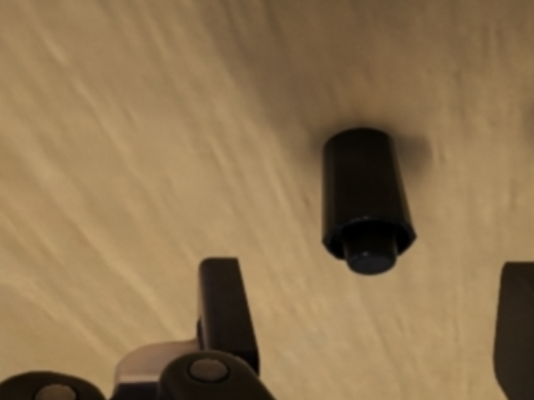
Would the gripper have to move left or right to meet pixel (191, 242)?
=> left
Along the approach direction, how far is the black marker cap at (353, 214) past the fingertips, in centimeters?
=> 2.0cm
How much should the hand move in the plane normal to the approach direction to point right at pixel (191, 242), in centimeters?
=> left 3.0cm, down 1.4cm
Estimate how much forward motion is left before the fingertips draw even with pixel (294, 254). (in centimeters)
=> 7.0cm
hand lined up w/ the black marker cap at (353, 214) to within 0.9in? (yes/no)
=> yes
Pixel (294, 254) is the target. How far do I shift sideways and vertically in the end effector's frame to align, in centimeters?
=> left 0.5cm, down 1.9cm
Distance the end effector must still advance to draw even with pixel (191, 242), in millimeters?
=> 67mm
